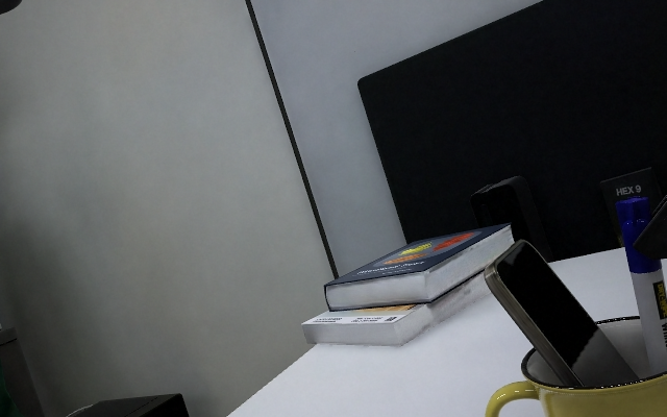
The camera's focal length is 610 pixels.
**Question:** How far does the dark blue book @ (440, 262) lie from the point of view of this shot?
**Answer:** About 0.81 meters from the camera.

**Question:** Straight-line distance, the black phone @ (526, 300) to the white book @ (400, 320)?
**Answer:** Approximately 0.45 meters.

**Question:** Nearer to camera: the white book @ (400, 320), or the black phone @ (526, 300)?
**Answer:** The black phone is the nearer one.

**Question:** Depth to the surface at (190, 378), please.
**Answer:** About 1.98 meters.

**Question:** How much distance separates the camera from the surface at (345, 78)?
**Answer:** About 1.45 meters.

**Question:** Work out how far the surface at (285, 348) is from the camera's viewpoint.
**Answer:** It's about 1.74 meters away.

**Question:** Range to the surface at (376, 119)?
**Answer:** Close to 1.42 meters.

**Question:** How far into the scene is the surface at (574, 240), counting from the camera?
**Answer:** It's roughly 1.24 meters from the lens.

